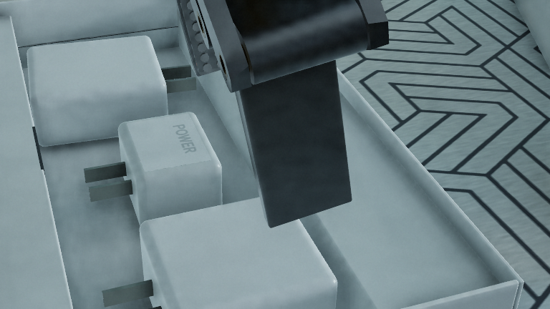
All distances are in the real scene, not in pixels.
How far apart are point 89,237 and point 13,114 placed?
0.060 m

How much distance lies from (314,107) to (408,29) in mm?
289

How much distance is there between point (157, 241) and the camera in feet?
0.852

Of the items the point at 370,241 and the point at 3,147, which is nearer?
the point at 370,241

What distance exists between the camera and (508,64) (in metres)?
0.434

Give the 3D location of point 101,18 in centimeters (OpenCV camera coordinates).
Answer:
(-8.9, -6.9, 41.5)

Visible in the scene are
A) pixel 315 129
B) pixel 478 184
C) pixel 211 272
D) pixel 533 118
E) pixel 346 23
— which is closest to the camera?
pixel 346 23

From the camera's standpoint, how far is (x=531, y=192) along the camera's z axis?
0.339m

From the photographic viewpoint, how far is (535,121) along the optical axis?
0.387m

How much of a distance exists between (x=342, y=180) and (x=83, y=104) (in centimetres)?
17.1

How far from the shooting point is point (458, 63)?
0.434 meters

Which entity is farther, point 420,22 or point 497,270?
point 420,22

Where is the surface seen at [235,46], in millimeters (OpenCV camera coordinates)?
(-7, -21, 154)

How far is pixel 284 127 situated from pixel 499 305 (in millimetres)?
94

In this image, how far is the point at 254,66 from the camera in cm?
15.5

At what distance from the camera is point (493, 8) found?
494 millimetres

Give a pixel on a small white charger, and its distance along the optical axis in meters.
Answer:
(150, 165), 0.298 meters

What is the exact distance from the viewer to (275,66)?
156 millimetres
